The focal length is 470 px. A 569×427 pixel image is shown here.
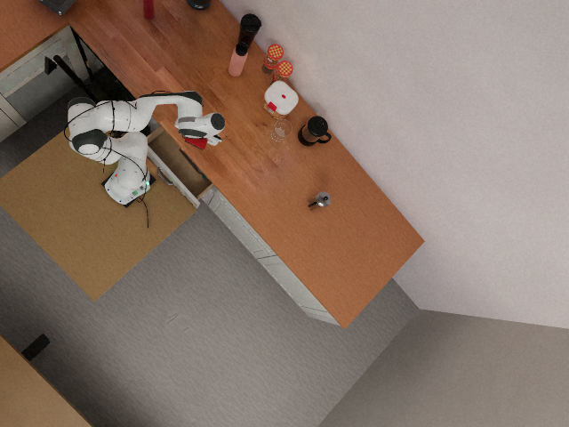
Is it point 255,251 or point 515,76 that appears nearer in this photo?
point 515,76

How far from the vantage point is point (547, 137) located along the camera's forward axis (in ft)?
4.754

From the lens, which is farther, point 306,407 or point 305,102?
point 306,407

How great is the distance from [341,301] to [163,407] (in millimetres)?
1320

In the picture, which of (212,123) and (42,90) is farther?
(42,90)

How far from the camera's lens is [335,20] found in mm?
1835

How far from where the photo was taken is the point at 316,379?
10.071ft

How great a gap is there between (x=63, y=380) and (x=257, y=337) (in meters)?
1.147

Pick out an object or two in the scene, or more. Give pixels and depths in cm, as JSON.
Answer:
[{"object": "clear drinking glass", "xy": [281, 131], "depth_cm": 240.8}, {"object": "pink water bottle", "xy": [233, 68], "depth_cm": 231.8}, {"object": "coffee maker", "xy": [304, 132], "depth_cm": 235.0}]

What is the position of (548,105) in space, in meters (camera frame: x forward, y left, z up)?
(1.366, -0.762, 0.311)

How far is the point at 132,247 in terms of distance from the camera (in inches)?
91.36

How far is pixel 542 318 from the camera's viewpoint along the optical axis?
217.7 cm

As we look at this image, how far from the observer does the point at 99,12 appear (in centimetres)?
227.6

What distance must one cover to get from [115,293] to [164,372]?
0.560 meters

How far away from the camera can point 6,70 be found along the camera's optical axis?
2204mm

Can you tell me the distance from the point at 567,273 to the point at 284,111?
1.387 metres

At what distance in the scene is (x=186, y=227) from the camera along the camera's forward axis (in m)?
2.994

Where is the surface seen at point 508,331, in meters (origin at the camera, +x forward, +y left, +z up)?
(2.371, -1.119, -0.589)
